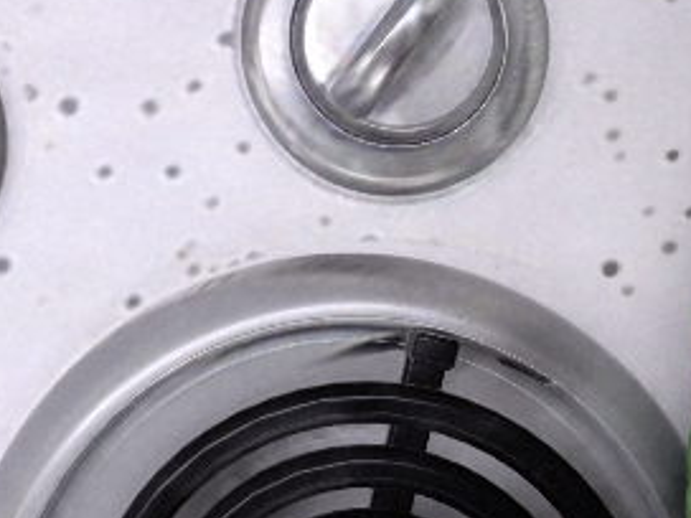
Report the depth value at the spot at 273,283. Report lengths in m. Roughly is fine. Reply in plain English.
The spot at 273,283 is at a depth of 0.22 metres.
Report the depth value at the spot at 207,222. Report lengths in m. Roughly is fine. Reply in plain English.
The spot at 207,222 is at a depth of 0.23 metres.
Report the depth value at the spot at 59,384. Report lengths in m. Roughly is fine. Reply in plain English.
The spot at 59,384 is at a depth of 0.22 metres.
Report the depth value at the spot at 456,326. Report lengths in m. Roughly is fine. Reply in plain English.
The spot at 456,326 is at a depth of 0.22 metres.
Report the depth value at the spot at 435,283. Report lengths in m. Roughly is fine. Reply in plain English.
The spot at 435,283 is at a depth of 0.22 metres.
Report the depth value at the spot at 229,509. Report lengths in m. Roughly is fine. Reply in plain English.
The spot at 229,509 is at a depth of 0.21 metres.
